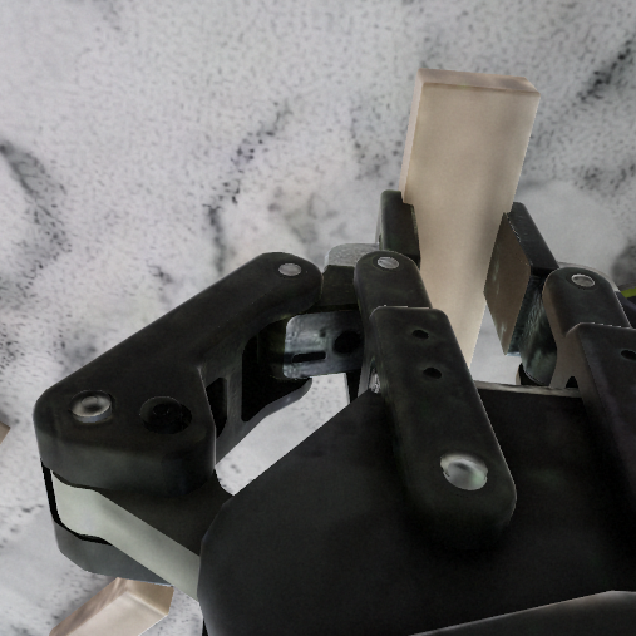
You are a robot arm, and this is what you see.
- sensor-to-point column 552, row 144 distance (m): 0.211
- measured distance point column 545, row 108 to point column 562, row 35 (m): 0.021
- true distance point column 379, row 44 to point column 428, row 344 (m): 0.131
